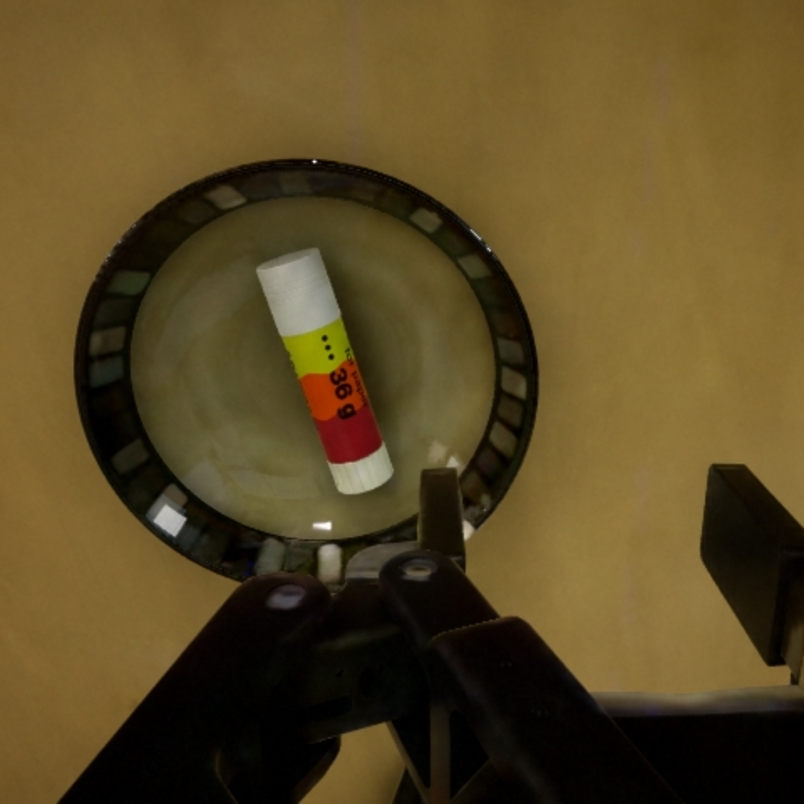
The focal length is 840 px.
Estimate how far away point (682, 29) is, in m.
0.377
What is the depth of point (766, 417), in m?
0.446
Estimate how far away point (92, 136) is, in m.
0.380
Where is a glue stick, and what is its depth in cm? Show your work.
Position in the image: (344, 382)
Opposite edges: (313, 331), (369, 490)
Apparent size = √((369 − 313)² + (490 − 331)²) = 169 px
Real size ≈ 8.1 cm
Depth = focal length × real size ÷ apparent size = 840 × 8.1 ÷ 169 = 40.3 cm
